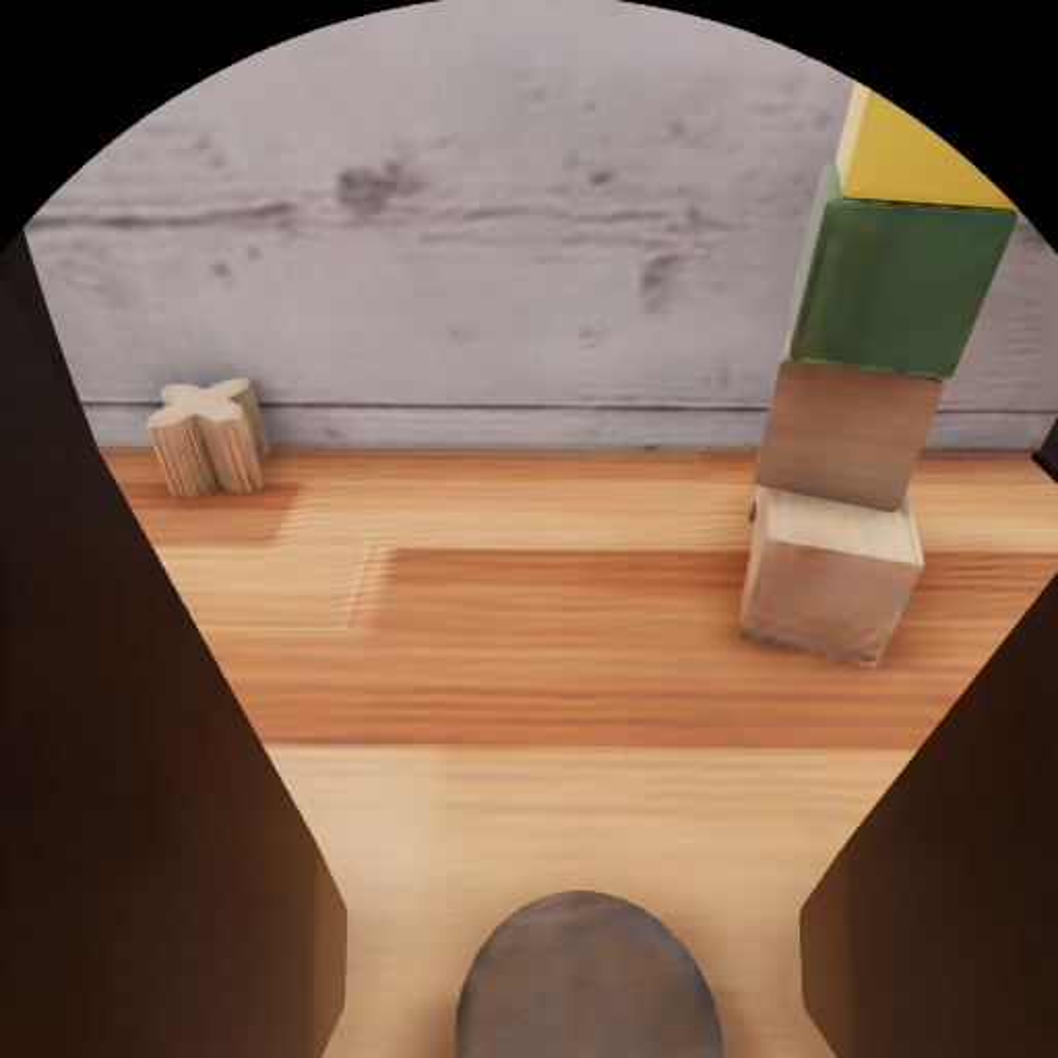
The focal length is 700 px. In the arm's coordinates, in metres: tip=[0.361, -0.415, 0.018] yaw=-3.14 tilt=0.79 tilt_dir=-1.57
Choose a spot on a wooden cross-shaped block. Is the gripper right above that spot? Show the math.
Wooden cross-shaped block: at (207, 445)
Spot straight below the gripper: (568, 1011)
Error right in the picture ≈ -0.096 m
Error up in the picture ≈ 0.130 m
Picture right, in the arm's axes = (cos(yaw), sin(yaw)) = (cos(-3.14), sin(-3.14)) = (-1.000, -0.002)
Picture up, in the arm's axes = (-sin(yaw), cos(yaw)) = (0.002, -1.000)
Move = error right × picture right + error up × picture up = -0.096 × (-1.000, -0.002) + 0.130 × (0.002, -1.000) = (0.096, -0.130) m
Target = tip + move = (0.361, -0.415) + (0.096, -0.130) = (0.457, -0.545) m
Length of the move = √(0.096² + (-0.130)²) = 0.162 m
Lined up (within 0.02 m)? 0.162 ≥ 0.02, so no
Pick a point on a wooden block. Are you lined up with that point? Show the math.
Wooden block: at (839, 606)
Spot straight below the gripper: (568, 1011)
Error right in the picture ≈ 0.057 m
Error up in the picture ≈ 0.067 m
Picture right, in the arm's axes = (cos(yaw), sin(yaw)) = (cos(-3.14), sin(-3.14)) = (-1.000, -0.002)
Picture up, in the arm's axes = (-sin(yaw), cos(yaw)) = (0.002, -1.000)
Move = error right × picture right + error up × picture up = 0.057 × (-1.000, -0.002) + 0.067 × (0.002, -1.000) = (-0.057, -0.067) m
Target = tip + move = (0.361, -0.415) + (-0.057, -0.067) = (0.304, -0.482) m
Length of the move = √((-0.057)² + (-0.067)²) = 0.088 m
Lined up (within 0.02 m)? 0.088 ≥ 0.02, so no
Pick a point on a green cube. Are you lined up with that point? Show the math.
Green cube: at (889, 310)
Spot straight below the gripper: (568, 1011)
Error right in the picture ≈ 0.056 m
Error up in the picture ≈ 0.082 m
Picture right, in the arm's axes = (cos(yaw), sin(yaw)) = (cos(-3.14), sin(-3.14)) = (-1.000, -0.002)
Picture up, in the arm's axes = (-sin(yaw), cos(yaw)) = (0.002, -1.000)
Move = error right × picture right + error up × picture up = 0.056 × (-1.000, -0.002) + 0.082 × (0.002, -1.000) = (-0.056, -0.082) m
Target = tip + move = (0.361, -0.415) + (-0.056, -0.082) = (0.305, -0.497) m
Length of the move = √((-0.056)² + (-0.082)²) = 0.099 m
Lined up (within 0.02 m)? 0.099 ≥ 0.02, so no
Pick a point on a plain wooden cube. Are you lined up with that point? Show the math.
Plain wooden cube: at (864, 441)
Spot straight below the gripper: (568, 1011)
Error right in the picture ≈ 0.059 m
Error up in the picture ≈ 0.082 m
Picture right, in the arm's axes = (cos(yaw), sin(yaw)) = (cos(-3.14), sin(-3.14)) = (-1.000, -0.002)
Picture up, in the arm's axes = (-sin(yaw), cos(yaw)) = (0.002, -1.000)
Move = error right × picture right + error up × picture up = 0.059 × (-1.000, -0.002) + 0.082 × (0.002, -1.000) = (-0.059, -0.082) m
Target = tip + move = (0.361, -0.415) + (-0.059, -0.082) = (0.302, -0.497) m
Length of the move = √((-0.059)² + (-0.082)²) = 0.101 m
Lined up (within 0.02 m)? 0.101 ≥ 0.02, so no
